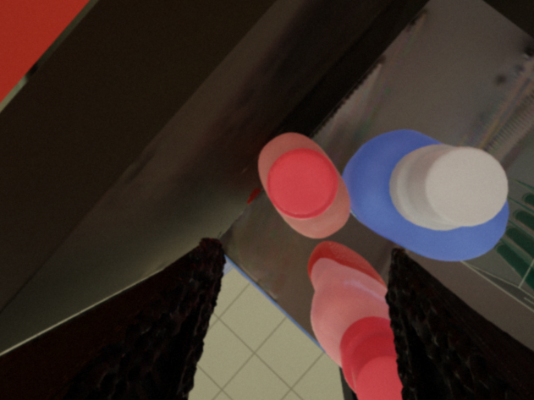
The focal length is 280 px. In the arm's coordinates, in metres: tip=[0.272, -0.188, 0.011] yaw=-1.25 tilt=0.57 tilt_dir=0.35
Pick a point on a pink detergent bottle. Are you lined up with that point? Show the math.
Pink detergent bottle: pixel (343, 279)
Spot straight below the gripper: (306, 232)
Gap right in the picture ≈ 0.025 m
Gap up in the picture ≈ -0.030 m
Picture right, in the arm's axes = (cos(yaw), sin(yaw)) = (cos(-1.25), sin(-1.25)) = (0.315, -0.949)
Picture up, in the arm's axes = (-sin(yaw), cos(yaw)) = (0.949, 0.315)
Move = gap right · picture right + gap up · picture up = 0.025 · (0.315, -0.949) + (-0.030) · (0.949, 0.315) = (-0.021, -0.033) m
Goal = tip + move = (0.272, -0.188) + (-0.021, -0.033) = (0.251, -0.221) m
Distance to move = √((-0.021)² + (-0.033)²) = 0.039 m
Lined up (within 0.02 m)? 0.039 ≥ 0.02, so no
